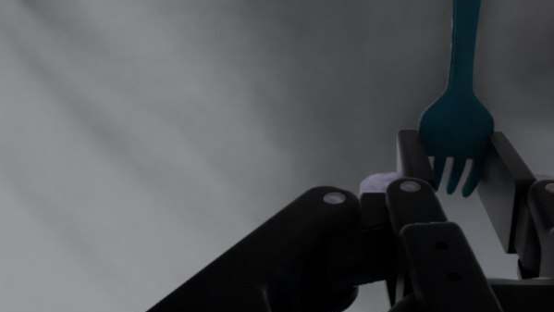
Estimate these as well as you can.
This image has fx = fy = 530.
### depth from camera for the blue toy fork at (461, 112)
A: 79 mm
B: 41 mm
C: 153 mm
C: 153 mm

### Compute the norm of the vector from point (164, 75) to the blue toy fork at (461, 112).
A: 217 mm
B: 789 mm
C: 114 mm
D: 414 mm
C: 114 mm

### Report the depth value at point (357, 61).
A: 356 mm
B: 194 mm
B: 194 mm

